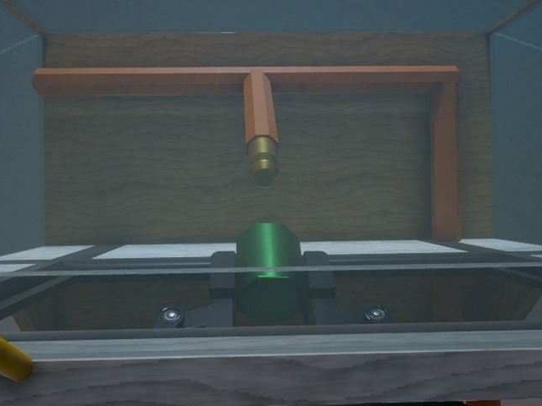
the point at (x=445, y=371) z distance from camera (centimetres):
8
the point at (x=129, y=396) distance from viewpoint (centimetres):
8
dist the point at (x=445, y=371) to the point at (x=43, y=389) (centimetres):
6
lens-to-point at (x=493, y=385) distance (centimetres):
8
